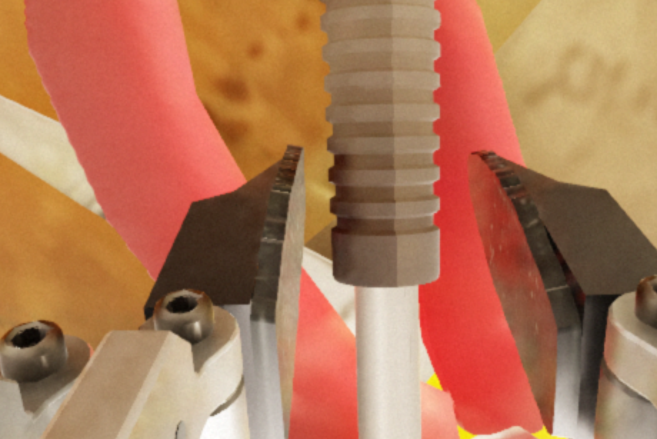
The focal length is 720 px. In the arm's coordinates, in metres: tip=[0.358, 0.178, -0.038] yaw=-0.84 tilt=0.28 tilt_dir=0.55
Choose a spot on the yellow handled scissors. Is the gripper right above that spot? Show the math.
Yellow handled scissors: at (6, 122)
Going straight down, the gripper lands at: (381, 163)
Offset right in the picture ~ -0.078 m
Offset up in the picture ~ 0.011 m
Picture right, in the arm's axes = (cos(yaw), sin(yaw)) = (cos(-0.84), sin(-0.84)) = (0.667, -0.745)
Picture up, in the arm's axes = (-sin(yaw), cos(yaw)) = (0.745, 0.667)
Move = offset right * picture right + offset up * picture up = -0.078 * (0.667, -0.745) + 0.011 * (0.745, 0.667) = (-0.044, 0.065) m
New position = tip + move = (0.358, 0.178) + (-0.044, 0.065) = (0.314, 0.243) m
Length of the move = sqrt((-0.044)**2 + 0.065**2) = 0.078 m
Lined up (within 0.02 m)? 0.078 >= 0.02, so no
